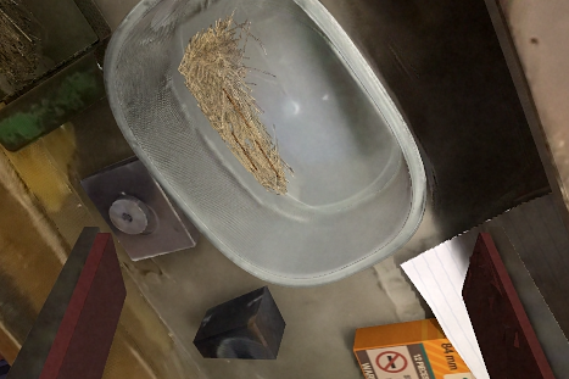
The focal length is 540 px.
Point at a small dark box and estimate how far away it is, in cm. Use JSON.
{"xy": [229, 330], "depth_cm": 33.5}
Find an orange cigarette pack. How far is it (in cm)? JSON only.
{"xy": [408, 357], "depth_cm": 32.9}
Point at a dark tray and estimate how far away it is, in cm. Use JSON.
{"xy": [66, 35], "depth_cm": 29.9}
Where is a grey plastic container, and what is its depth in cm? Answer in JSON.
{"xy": [361, 135], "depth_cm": 28.5}
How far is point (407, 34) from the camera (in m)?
0.257
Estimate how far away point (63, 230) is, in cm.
33.8
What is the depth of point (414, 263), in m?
0.301
